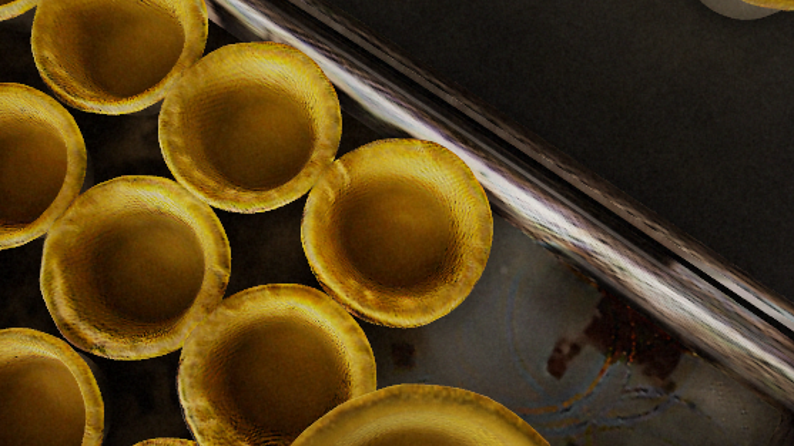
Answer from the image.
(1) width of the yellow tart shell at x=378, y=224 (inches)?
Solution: 2.5 in
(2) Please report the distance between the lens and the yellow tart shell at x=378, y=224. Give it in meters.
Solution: 0.156 m
